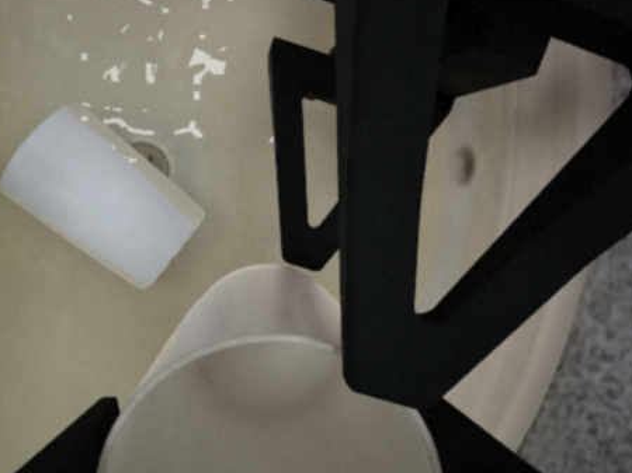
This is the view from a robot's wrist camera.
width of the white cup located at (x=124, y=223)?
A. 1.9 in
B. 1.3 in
A
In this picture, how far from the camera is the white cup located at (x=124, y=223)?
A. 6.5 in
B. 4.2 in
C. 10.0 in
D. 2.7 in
C
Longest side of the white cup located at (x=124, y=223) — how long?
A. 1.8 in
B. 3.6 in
B
